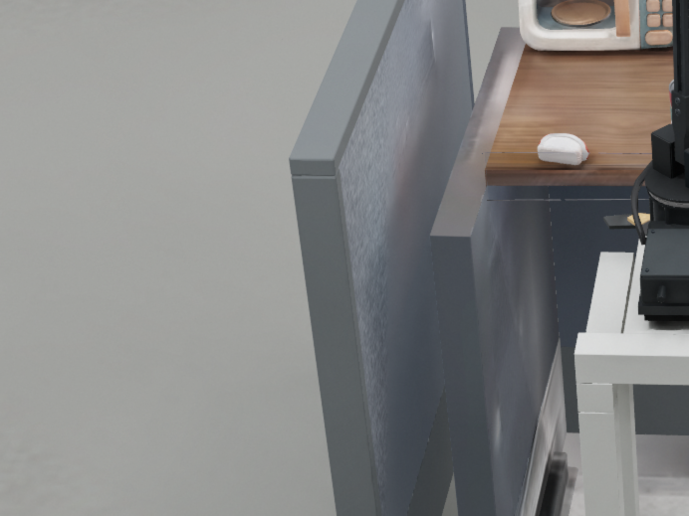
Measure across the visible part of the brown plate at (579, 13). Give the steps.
Physical span ≈ 7.9 cm
Edge pixels: (550, 13), (610, 13)
Apparent span = 610 - 550 = 60 px
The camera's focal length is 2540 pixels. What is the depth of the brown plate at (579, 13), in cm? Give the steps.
Distance = focal length · physical span / apparent span = 2540 · 7.9 / 60 = 334.4 cm
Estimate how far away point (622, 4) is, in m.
3.289
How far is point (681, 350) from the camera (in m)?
2.766
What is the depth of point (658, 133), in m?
2.865
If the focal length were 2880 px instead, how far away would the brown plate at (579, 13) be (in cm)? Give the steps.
Distance = focal length · physical span / apparent span = 2880 · 7.9 / 60 = 379.2 cm
